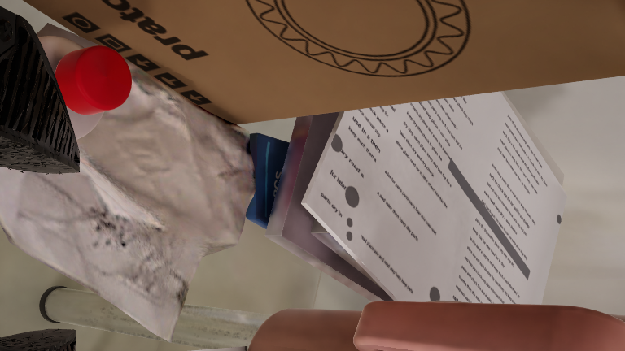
- Estimate depth: point x=163, y=141.
- 379 mm
- Which one's nearer, point x=487, y=261 or point x=461, y=76?
- point x=461, y=76
- please estimate depth for point x=430, y=22
- 278 mm
- What's the distance between point x=430, y=22 and point x=527, y=320?
- 121 mm
